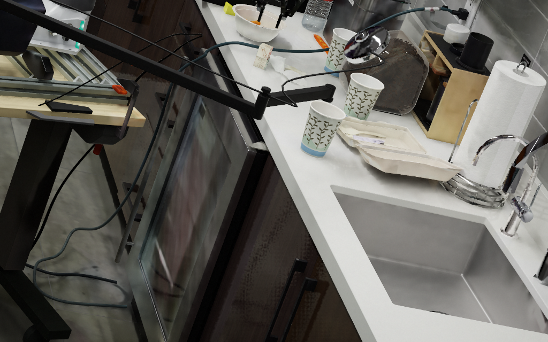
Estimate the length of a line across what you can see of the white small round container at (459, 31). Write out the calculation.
Physical size: about 6.0 cm
Edge pixels: (445, 30), (467, 38)
Size in pixels = sqrt((467 - 445)^2 + (38 - 30)^2) = 23 px
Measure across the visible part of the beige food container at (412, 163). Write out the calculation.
Physical size: about 28.2 cm
Edge pixels: (340, 135), (453, 164)
Size in pixels = sqrt((453 - 340)^2 + (164 - 135)^2) = 117 px
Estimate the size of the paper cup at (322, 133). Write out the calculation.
Physical size: about 13.3 cm
Edge pixels: (317, 157), (329, 103)
Size in pixels = sqrt((329 - 317)^2 + (157 - 103)^2) = 55 px
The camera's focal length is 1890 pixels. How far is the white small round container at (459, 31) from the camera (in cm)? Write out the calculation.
Distance = focal length * physical size / size in pixels = 1890 * 6.0 / 23 = 493.0 cm
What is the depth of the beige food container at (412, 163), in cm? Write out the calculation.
Distance = focal length * physical size / size in pixels = 1890 * 28.2 / 117 = 455.5 cm
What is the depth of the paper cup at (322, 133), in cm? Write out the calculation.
Distance = focal length * physical size / size in pixels = 1890 * 13.3 / 55 = 457.0 cm
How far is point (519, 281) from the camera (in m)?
4.287
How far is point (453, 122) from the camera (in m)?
4.838
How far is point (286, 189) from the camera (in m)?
4.377
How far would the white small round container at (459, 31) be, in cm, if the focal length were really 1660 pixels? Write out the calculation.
Distance = focal length * physical size / size in pixels = 1660 * 6.0 / 23 = 433.0 cm
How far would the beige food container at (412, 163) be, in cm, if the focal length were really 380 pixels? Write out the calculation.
Distance = focal length * physical size / size in pixels = 380 * 28.2 / 117 = 91.6 cm
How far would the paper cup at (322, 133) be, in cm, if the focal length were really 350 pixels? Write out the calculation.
Distance = focal length * physical size / size in pixels = 350 * 13.3 / 55 = 84.6 cm
